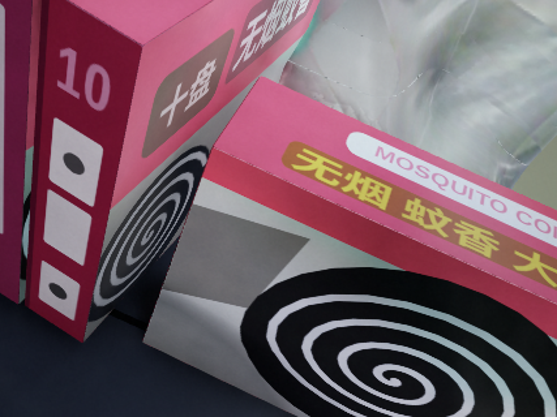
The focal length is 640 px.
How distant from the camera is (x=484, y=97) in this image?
0.968 ft

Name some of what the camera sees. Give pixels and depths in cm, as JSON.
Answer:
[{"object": "plastic pack", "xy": [487, 89], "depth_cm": 29.5}]

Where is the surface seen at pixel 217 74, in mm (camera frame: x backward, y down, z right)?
(-196, -41, -19)

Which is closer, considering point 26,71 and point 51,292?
point 26,71

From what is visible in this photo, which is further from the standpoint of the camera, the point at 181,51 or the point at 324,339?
the point at 324,339

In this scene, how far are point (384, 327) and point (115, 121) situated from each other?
0.10 metres

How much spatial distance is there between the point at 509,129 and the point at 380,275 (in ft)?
0.46

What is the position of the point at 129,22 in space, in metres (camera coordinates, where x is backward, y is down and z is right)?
(-0.141, -0.041, -0.033)

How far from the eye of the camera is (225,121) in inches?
9.32

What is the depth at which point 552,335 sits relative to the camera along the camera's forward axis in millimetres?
173

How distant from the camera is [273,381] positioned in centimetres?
23.3

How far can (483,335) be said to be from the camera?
18.2 centimetres

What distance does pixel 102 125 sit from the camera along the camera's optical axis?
0.520 feet

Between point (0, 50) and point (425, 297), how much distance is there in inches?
5.01

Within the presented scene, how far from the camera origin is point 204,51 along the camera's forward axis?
174 mm

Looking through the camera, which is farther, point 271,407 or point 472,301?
point 271,407

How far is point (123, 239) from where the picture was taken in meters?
0.21

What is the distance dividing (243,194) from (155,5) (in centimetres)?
5.3
